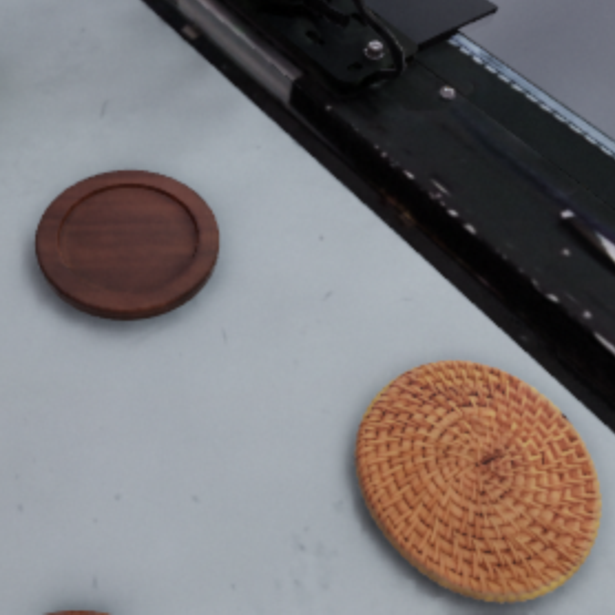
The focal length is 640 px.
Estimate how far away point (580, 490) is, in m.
0.263
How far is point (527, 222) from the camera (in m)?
0.350
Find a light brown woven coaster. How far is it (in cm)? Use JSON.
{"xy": [532, 523], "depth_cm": 25.4}
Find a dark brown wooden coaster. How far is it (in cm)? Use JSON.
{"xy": [102, 244], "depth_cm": 31.7}
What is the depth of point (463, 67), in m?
0.421
